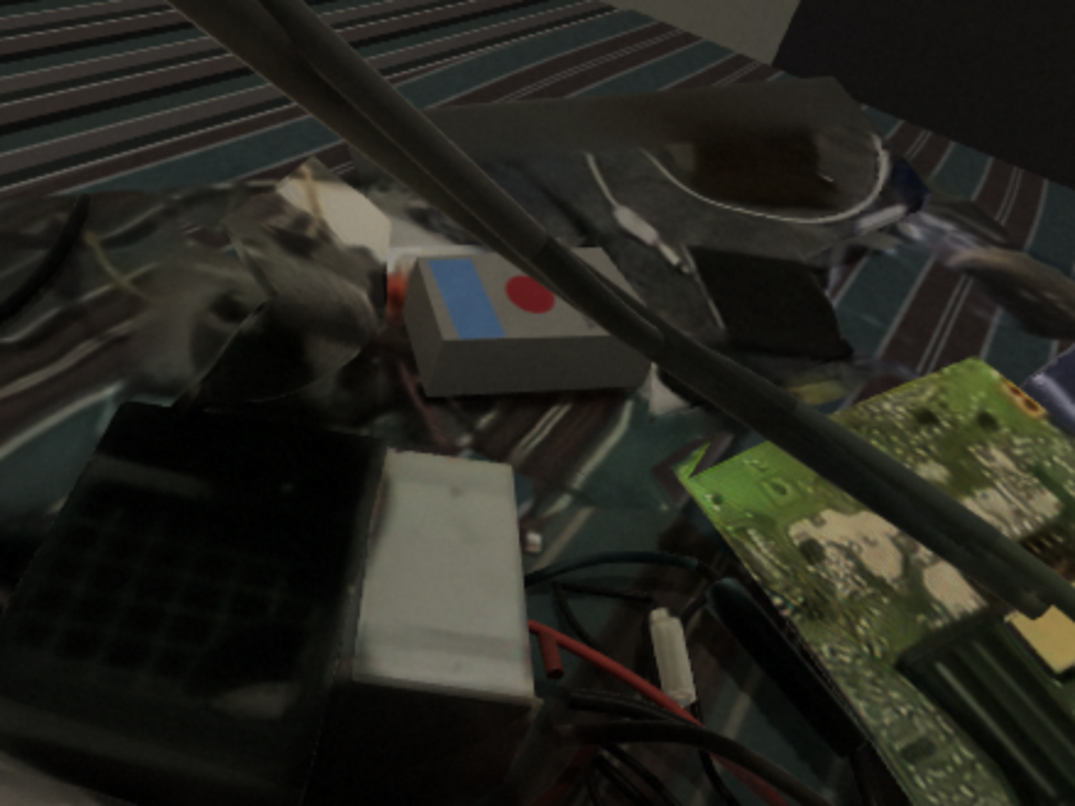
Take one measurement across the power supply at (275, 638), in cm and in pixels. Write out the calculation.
Physical size ≈ 12.6 cm
Endpoints: (9, 598), (533, 677)
Size in pixels = √((533 − 9)² + (677 − 598)²) = 530 px
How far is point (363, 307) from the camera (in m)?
0.33
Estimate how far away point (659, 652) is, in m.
0.30
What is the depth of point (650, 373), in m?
0.45
